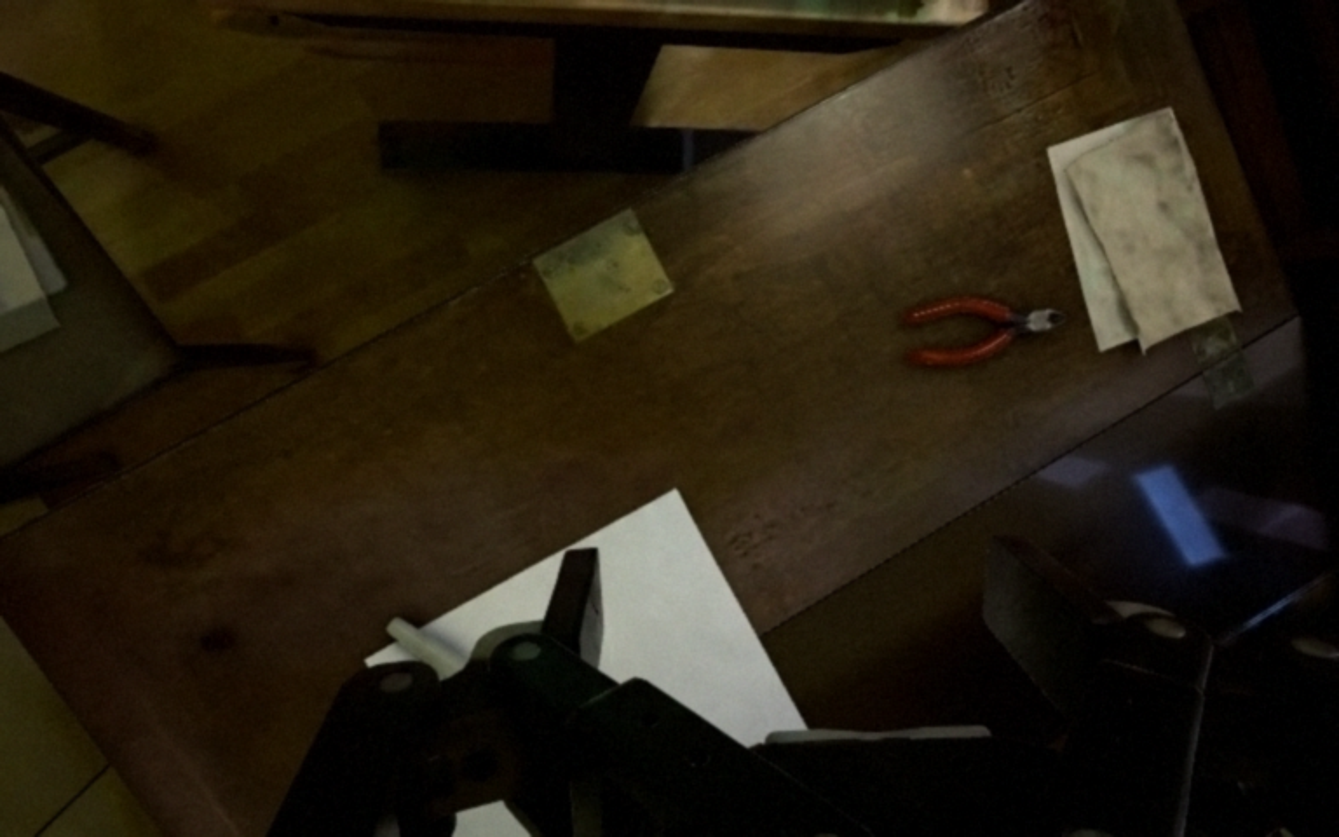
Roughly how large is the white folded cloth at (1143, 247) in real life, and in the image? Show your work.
Actual size: about 17.0 cm
Edge pixels: (1105, 129), (1172, 334)
Size in the image = sqrt((1172 - 1105)^2 + (334 - 129)^2) = 216 px
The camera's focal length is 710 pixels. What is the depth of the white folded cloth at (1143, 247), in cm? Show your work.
Depth = focal length * actual size / size in the image = 710 * 17.0 / 216 = 55.9 cm
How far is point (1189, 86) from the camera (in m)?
0.56
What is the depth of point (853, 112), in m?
0.52
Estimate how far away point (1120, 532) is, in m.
0.59
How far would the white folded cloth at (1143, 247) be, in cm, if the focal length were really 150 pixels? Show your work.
Depth = focal length * actual size / size in the image = 150 * 17.0 / 216 = 11.8 cm
